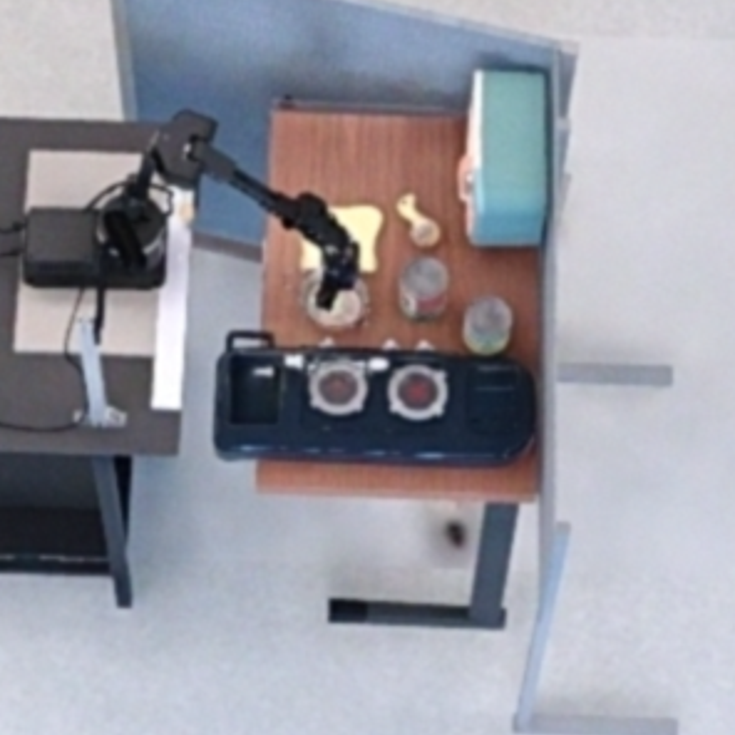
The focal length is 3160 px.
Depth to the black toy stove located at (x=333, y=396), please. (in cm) 445 cm
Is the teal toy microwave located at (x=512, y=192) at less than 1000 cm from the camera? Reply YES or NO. YES
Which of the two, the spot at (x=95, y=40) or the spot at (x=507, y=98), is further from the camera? The spot at (x=95, y=40)
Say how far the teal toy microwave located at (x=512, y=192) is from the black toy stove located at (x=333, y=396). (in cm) 38 cm
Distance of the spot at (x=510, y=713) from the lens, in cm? 507 cm
